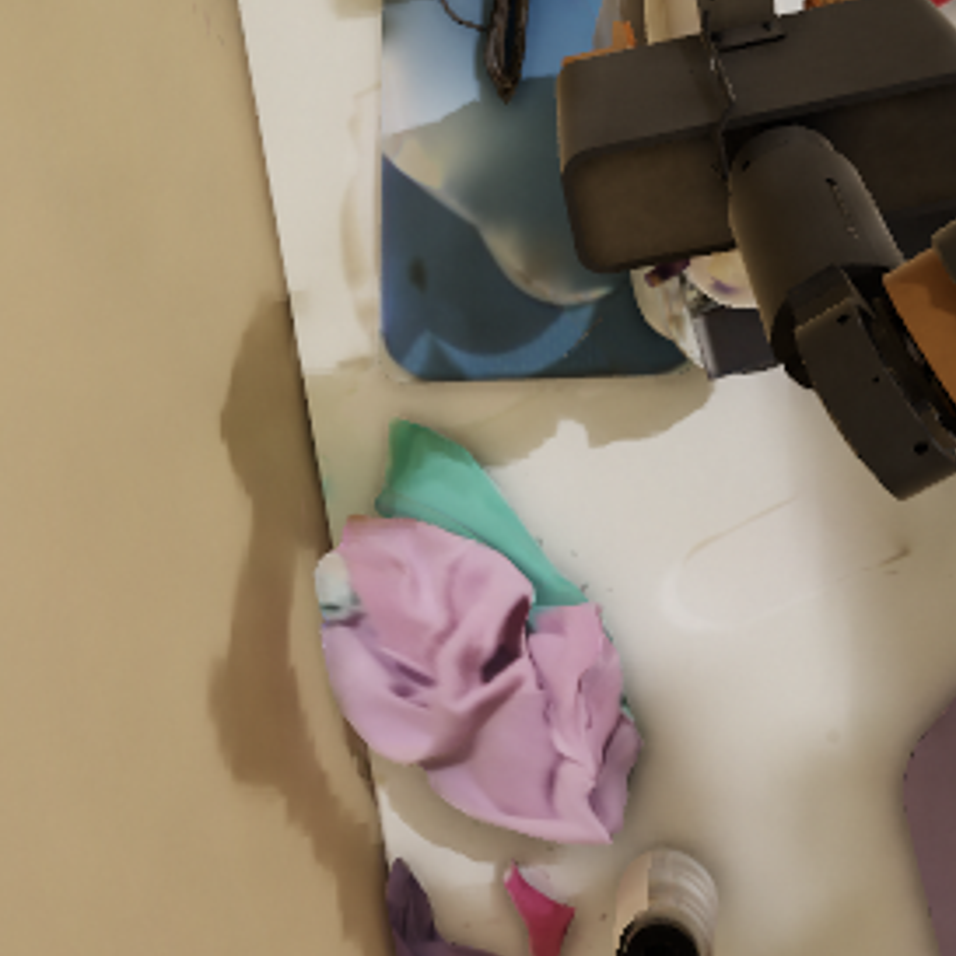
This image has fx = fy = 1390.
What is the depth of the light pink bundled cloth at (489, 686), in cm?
75.7
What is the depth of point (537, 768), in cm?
74.0
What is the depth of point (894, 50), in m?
0.465
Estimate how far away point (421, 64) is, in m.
0.852
